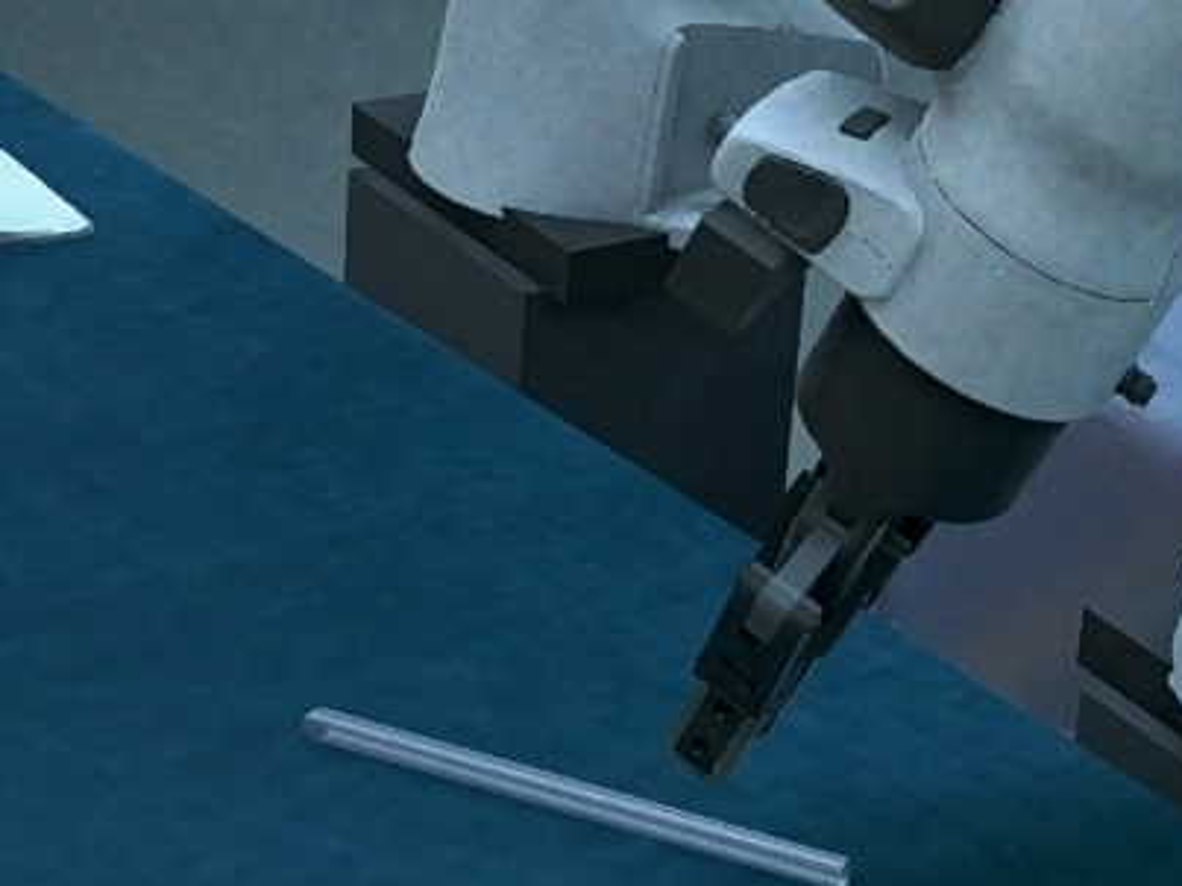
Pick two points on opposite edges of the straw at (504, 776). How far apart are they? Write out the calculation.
True size: about 18.9 cm
Endpoints: (303, 718), (849, 876)
Size in pixels = sqrt((849 - 303)^2 + (876 - 718)^2) = 568 px
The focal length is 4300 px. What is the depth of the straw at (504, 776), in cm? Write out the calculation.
Depth = focal length * true size / size in pixels = 4300 * 18.9 / 568 = 143.1 cm
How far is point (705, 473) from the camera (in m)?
1.820
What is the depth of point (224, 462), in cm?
155.5
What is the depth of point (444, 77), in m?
1.753
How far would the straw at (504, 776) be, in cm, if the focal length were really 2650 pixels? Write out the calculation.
Depth = focal length * true size / size in pixels = 2650 * 18.9 / 568 = 88.2 cm
